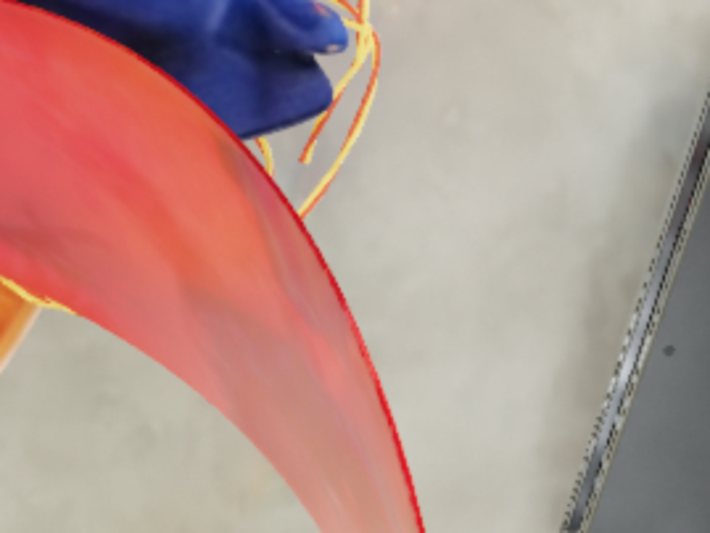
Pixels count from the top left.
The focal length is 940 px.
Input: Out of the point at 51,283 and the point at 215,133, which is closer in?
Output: The point at 215,133
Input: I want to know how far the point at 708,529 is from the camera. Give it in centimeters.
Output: 87.3 centimeters
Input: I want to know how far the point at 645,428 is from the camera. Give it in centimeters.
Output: 86.1 centimeters
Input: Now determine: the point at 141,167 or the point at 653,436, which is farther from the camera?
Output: The point at 653,436
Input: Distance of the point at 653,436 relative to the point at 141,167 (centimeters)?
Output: 77.5 centimeters
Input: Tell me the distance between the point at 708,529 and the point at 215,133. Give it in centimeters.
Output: 86.4 centimeters
